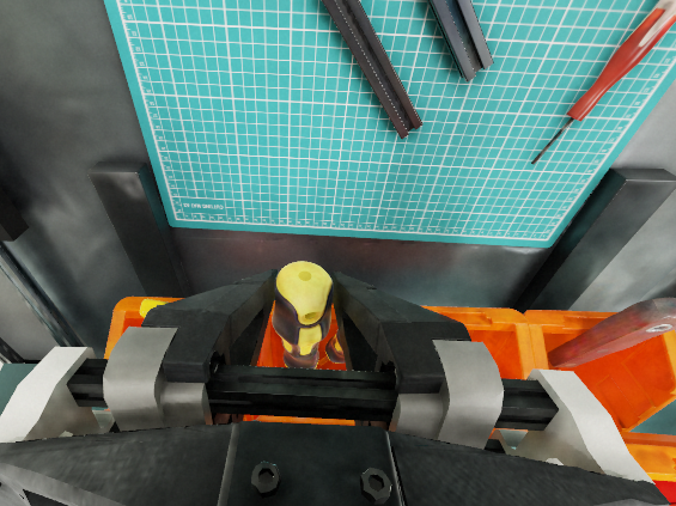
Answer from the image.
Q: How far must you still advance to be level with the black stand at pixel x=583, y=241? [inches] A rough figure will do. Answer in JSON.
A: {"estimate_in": 7}
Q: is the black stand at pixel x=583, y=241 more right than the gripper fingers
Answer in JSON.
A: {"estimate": true}
